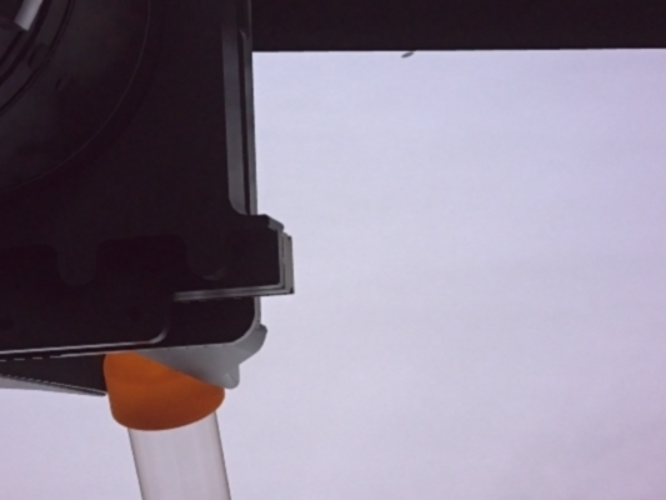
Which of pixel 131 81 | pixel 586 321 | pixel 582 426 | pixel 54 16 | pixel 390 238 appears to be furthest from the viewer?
pixel 390 238

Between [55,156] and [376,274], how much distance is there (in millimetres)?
615

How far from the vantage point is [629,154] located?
3.715ft

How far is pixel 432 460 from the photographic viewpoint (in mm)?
945

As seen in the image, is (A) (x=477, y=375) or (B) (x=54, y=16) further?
(A) (x=477, y=375)

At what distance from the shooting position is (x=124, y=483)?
0.960m

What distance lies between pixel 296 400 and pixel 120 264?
0.521 meters

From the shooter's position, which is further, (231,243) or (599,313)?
(599,313)

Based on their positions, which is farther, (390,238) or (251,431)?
(390,238)

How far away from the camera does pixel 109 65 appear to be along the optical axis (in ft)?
1.481

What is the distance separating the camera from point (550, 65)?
48.06 inches

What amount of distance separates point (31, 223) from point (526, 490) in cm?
46.4

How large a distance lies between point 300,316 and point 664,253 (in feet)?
0.407

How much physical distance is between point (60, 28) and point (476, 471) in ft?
1.718

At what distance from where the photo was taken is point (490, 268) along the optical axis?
3.487ft

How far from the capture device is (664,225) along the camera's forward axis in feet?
3.521

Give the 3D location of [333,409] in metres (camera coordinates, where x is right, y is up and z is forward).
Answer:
(0.000, -0.050, 0.985)

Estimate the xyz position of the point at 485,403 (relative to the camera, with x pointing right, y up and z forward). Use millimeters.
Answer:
(47, -48, 974)

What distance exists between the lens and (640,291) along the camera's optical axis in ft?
3.378

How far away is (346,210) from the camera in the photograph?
1.123m

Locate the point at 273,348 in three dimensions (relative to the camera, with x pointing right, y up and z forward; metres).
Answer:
(-0.020, -0.032, 1.031)

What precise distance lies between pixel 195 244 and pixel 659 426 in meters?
0.493

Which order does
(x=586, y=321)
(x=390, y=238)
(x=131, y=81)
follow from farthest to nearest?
(x=390, y=238) > (x=586, y=321) > (x=131, y=81)
